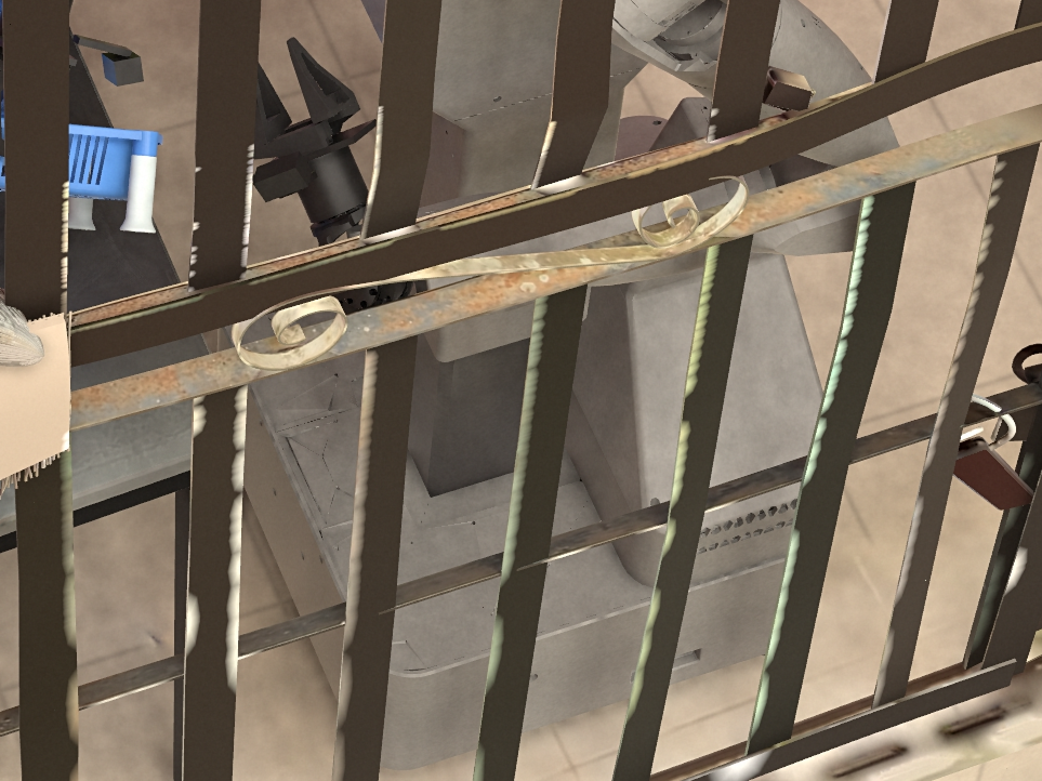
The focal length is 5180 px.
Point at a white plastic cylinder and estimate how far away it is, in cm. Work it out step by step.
Position in the image: (136, 183)
Edges: (137, 231), (144, 155)
Apparent size = sqrt((144 - 137)**2 + (231 - 155)**2) = 76 px
True size ~ 6.6 cm
Depth = focal length * true size / apparent size = 5180 * 6.6 / 76 = 449.8 cm
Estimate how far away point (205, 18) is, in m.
3.871
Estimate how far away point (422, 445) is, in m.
5.135
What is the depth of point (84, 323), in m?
4.092
